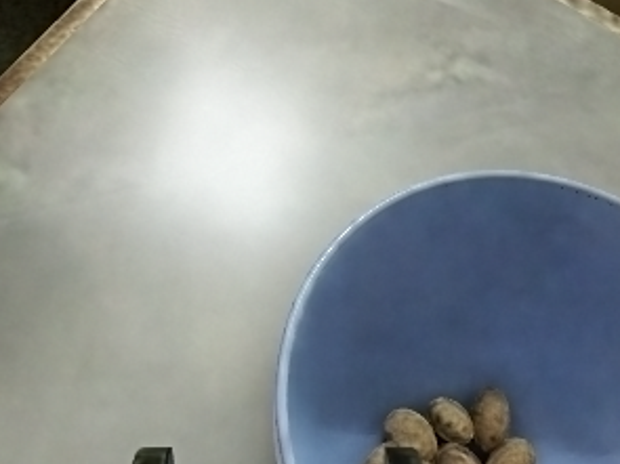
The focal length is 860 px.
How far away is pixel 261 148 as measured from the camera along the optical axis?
1.114 ft

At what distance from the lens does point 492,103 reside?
37.4 centimetres

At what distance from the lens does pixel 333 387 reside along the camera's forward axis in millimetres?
274

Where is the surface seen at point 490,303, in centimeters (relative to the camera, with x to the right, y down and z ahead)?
(6.2, 2.5, 29.5)

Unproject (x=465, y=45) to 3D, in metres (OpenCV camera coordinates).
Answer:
(0.068, -0.081, 0.388)

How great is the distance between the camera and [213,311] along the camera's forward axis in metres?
0.301

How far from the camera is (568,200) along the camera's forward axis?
0.870ft

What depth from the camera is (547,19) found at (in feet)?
1.332

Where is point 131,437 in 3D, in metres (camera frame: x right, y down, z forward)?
(-0.058, 0.067, 0.273)

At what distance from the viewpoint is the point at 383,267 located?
0.271 metres

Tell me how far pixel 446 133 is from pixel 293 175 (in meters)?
0.070

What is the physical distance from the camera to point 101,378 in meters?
0.281

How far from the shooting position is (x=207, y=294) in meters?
0.304

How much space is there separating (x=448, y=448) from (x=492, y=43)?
195 mm

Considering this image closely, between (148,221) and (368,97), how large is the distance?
109mm
